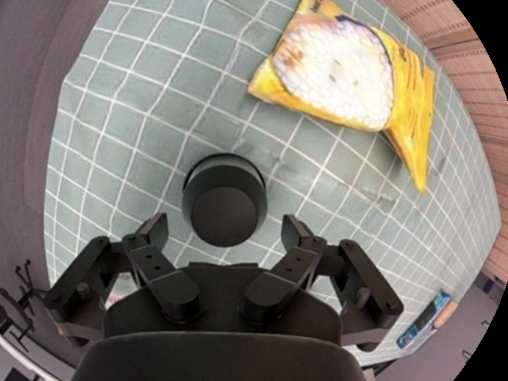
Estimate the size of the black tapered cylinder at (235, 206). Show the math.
Actual span ≈ 6.6 cm
Edges: (188, 182), (264, 221)
Apparent span = √((264 - 188)² + (221 - 182)²) = 85 px
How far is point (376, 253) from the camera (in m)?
0.242
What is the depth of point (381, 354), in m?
0.368
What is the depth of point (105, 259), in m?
0.093
